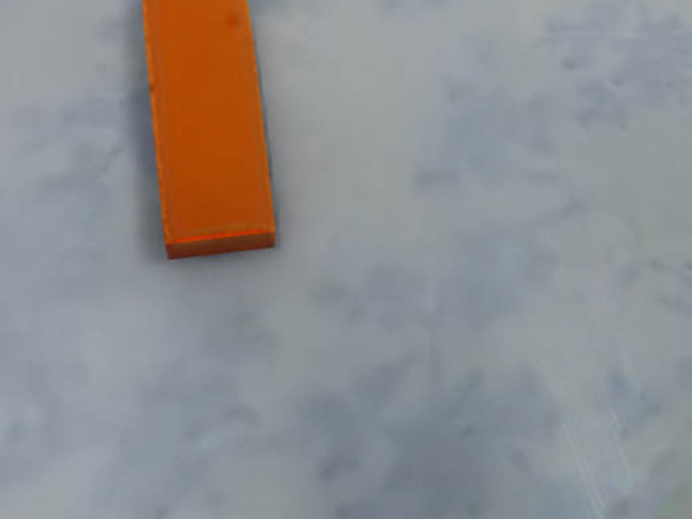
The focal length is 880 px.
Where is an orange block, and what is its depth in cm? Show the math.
Pixel: (210, 113)
Edges: (151, 116), (260, 104)
Apparent size = sqrt((260 - 151)**2 + (116 - 104)**2) = 110 px
Real size ~ 3.1 cm
Depth = focal length * real size / apparent size = 880 * 3.1 / 110 = 24.8 cm
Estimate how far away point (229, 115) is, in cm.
25.8
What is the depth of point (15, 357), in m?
0.231
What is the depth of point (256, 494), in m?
0.226
